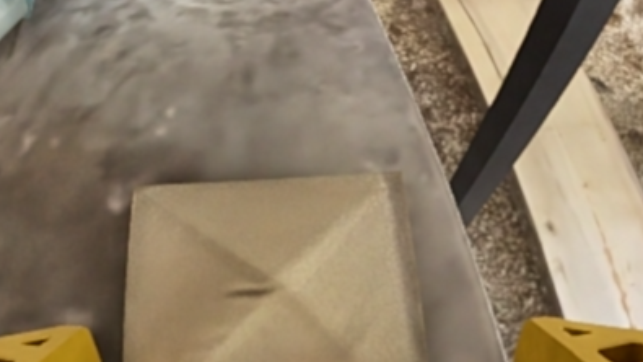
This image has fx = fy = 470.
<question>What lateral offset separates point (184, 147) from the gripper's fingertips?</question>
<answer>Estimate: 35 millimetres left.</answer>
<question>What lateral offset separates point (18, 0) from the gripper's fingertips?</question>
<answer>Estimate: 104 millimetres left.</answer>
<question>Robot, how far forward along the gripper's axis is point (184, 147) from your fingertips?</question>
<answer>That'd be 55 millimetres.</answer>
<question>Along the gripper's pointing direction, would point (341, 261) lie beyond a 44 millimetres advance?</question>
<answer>no</answer>
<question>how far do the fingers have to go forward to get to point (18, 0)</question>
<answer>Point (18, 0) is 85 millimetres ahead.</answer>
